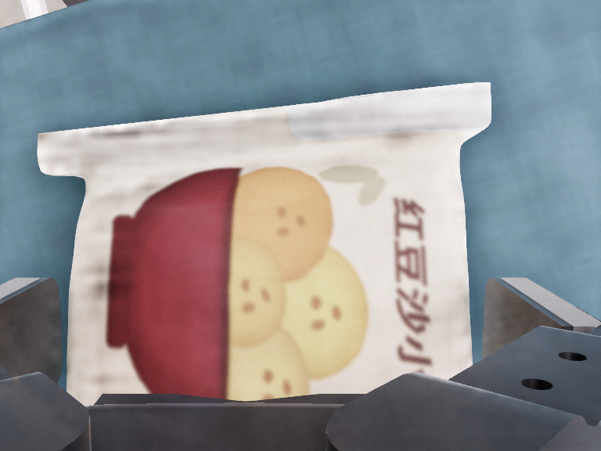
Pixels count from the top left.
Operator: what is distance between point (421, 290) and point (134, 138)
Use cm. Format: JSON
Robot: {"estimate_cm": 6.7}
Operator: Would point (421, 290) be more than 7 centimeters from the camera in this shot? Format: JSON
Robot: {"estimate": true}
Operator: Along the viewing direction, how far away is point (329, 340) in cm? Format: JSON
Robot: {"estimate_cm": 12.0}
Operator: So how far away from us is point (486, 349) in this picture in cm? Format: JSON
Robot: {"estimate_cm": 12.6}
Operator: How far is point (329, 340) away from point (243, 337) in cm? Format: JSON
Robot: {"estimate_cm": 1.6}
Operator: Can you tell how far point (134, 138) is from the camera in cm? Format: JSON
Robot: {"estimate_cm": 13.4}
